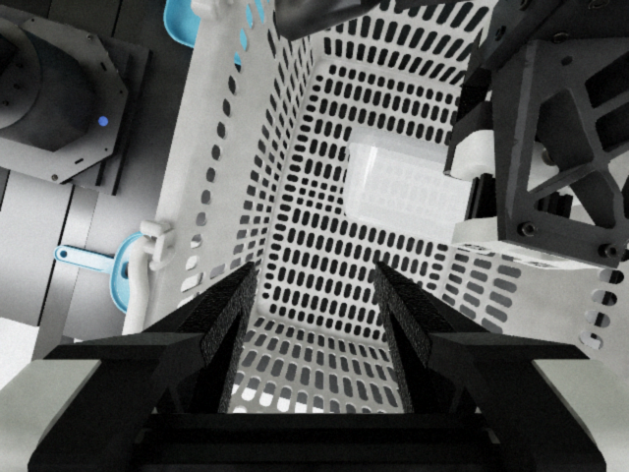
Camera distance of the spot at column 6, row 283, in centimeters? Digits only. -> 41.7
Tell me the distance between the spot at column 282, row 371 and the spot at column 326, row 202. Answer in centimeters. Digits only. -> 22.2
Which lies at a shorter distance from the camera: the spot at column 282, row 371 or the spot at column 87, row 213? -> spot at column 282, row 371
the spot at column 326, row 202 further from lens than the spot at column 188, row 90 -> Yes
